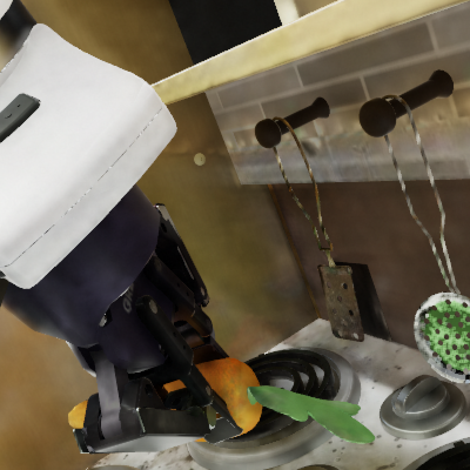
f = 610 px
### From end to end, how long is the hob knob located at (x=420, y=403)?
3.5 cm

### Looking at the hob knob located at (x=420, y=403), how wide is it?
2.3 cm

### Which is farther away in this picture, the hanging spatula located at (x=348, y=302) or the hanging strainer located at (x=420, y=324)?
The hanging spatula

### The hanging strainer located at (x=420, y=324) to the hob knob located at (x=420, y=403), how far?
7.7 cm

